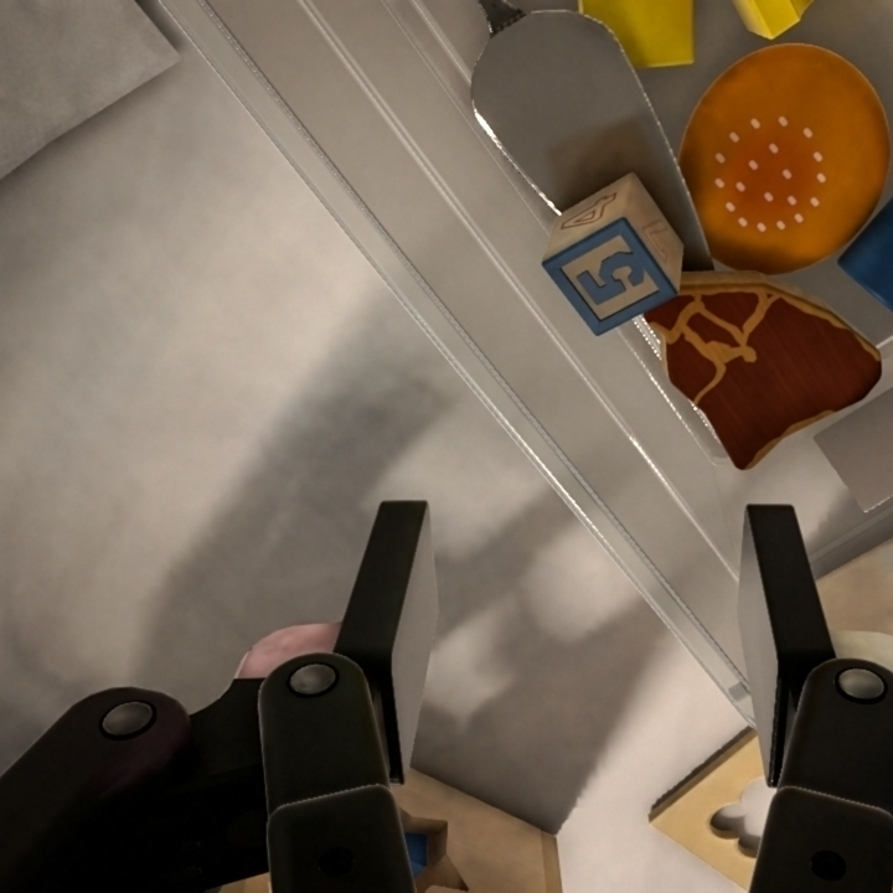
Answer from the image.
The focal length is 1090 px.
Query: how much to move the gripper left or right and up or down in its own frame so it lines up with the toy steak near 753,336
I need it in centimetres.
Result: 5.3 centimetres to the right / 4.2 centimetres down
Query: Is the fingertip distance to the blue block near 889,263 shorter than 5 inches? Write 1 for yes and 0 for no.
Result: 0
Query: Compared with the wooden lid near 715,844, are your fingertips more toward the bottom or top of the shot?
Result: top
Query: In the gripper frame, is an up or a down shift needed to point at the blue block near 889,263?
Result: down
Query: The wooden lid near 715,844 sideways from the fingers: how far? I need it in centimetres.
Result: 5.4 centimetres to the right
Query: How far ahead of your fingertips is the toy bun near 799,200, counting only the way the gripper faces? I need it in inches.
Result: about 7.5 inches
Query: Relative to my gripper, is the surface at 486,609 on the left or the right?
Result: left
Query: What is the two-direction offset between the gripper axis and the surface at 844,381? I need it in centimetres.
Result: 8.5 centimetres to the right / 6.2 centimetres down
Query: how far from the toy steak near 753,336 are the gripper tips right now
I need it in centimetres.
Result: about 19.4 centimetres
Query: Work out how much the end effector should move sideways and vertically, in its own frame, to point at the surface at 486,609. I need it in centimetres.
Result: 3.8 centimetres to the left / 15.6 centimetres down
